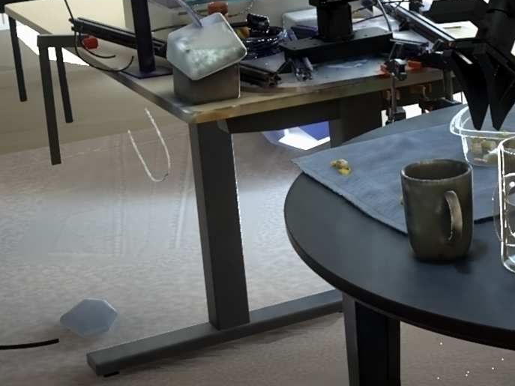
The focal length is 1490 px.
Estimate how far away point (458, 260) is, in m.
1.82
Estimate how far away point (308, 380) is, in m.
3.25
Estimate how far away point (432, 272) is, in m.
1.79
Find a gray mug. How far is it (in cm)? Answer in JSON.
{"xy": [431, 196], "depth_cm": 178.3}
